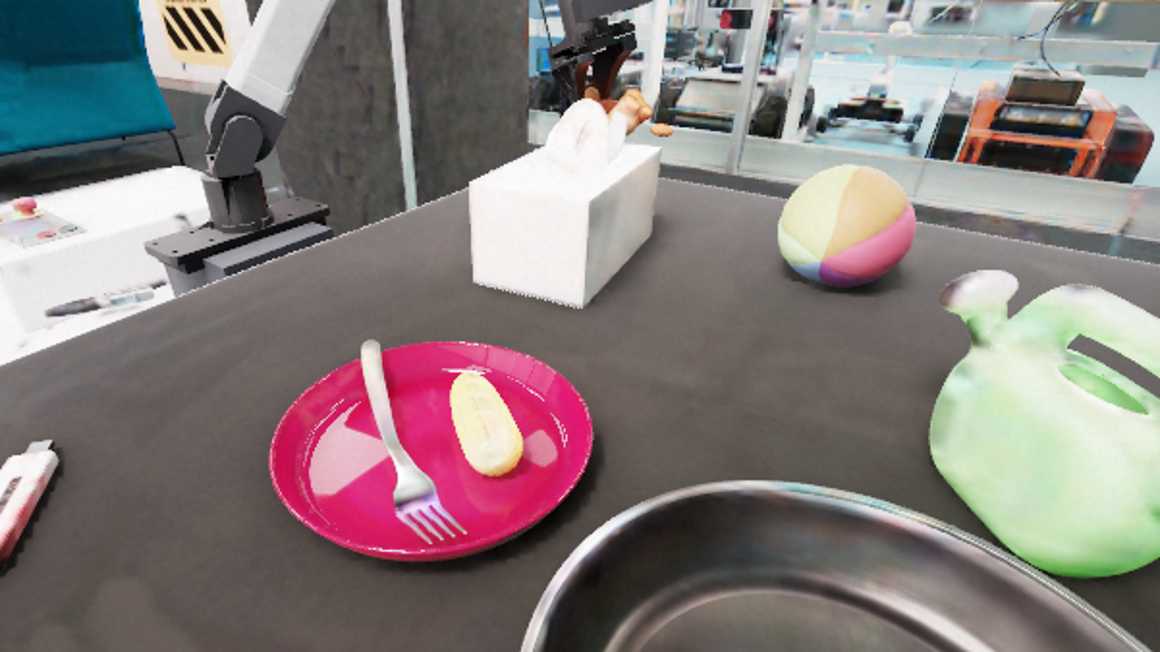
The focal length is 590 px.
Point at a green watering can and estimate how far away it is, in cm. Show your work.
Position in the image: (1124, 473)
Edges: (1084, 578), (1102, 289)
Size in pixels = √((1102 - 1084)² + (578 - 289)²) = 290 px
Actual size ≈ 13.4 cm
Distance = focal length × actual size / size in pixels = 590 × 13.4 / 290 = 27.3 cm
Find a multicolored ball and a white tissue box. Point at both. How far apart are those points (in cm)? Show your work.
Multicolored ball: pixel (832, 215), depth ≈ 50.6 cm
White tissue box: pixel (560, 245), depth ≈ 50.4 cm
Offset in the image plane ≈ 23.4 cm
Depth offset = 50.6 - 50.4 = 0.2 cm
Distance = √(offset in the image plane² + depth offset²) = √(23.4² + 0.2²) = 23.4 cm
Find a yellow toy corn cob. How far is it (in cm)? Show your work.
Position in the image: (493, 419)
Edges: (457, 436), (508, 411)
Size in pixels = √((508 - 457)² + (436 - 411)²) = 57 px
Actual size ≈ 3.3 cm
Distance = focal length × actual size / size in pixels = 590 × 3.3 / 57 = 34.2 cm
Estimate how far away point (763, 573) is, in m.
0.283
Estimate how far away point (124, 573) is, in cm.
29.2
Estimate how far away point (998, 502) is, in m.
0.299
